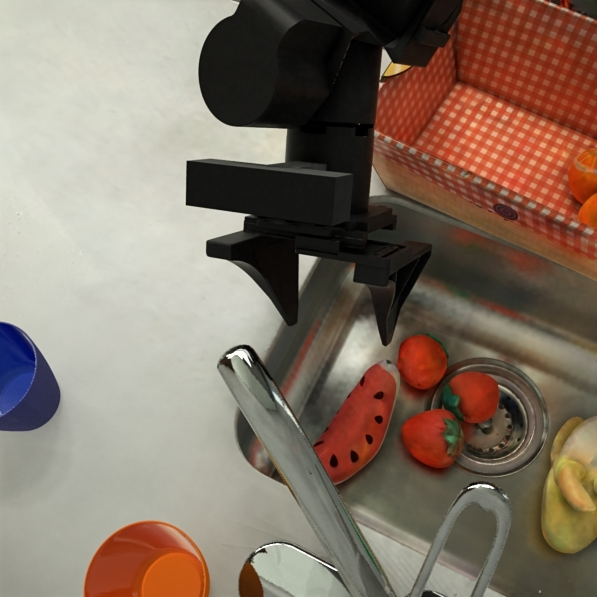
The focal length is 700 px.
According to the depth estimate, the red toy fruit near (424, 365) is 67 cm from the camera.
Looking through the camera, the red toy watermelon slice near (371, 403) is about 65 cm away.
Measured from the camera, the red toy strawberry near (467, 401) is 66 cm away.
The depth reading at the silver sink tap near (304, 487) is 41 cm.
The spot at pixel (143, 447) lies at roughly 55 cm from the camera.
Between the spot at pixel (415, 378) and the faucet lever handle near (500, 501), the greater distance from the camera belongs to the spot at pixel (415, 378).
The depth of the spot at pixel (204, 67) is 39 cm.
